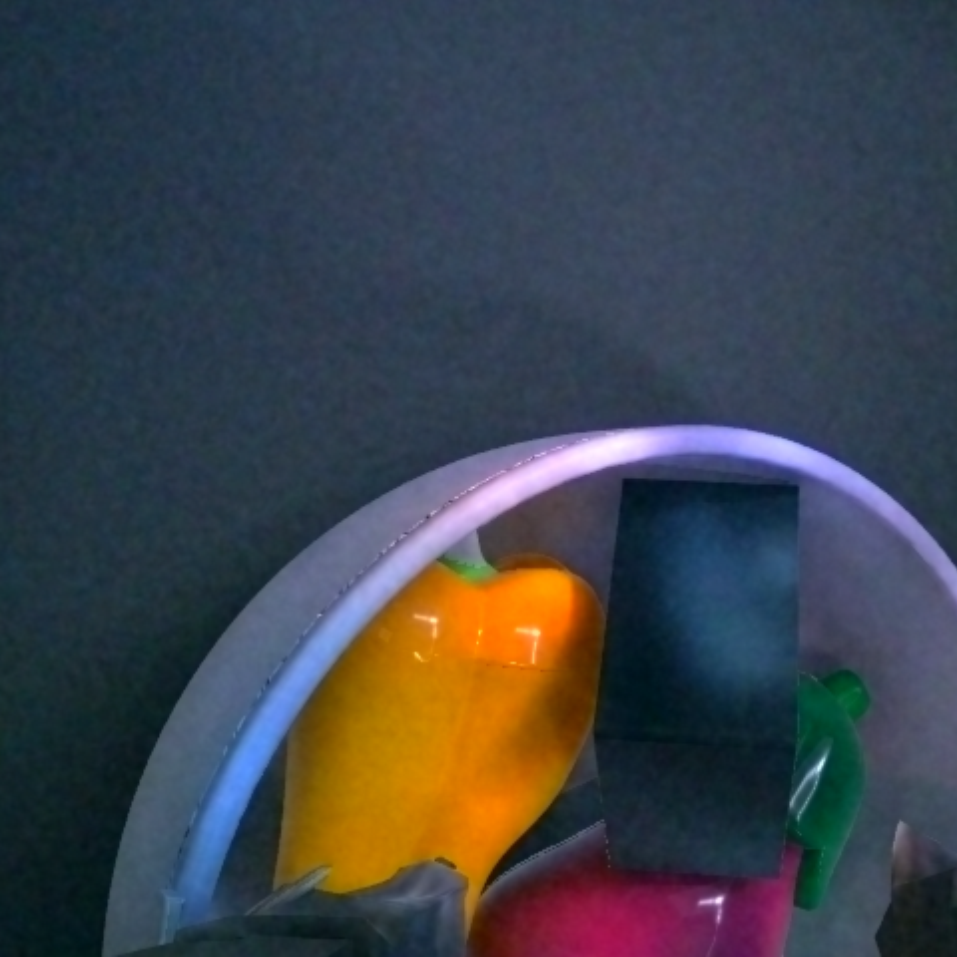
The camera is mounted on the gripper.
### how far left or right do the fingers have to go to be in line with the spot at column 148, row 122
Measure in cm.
Left by 6.4 cm.

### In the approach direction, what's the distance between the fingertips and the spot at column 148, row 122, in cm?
About 6.2 cm.

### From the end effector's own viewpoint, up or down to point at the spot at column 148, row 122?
Up.

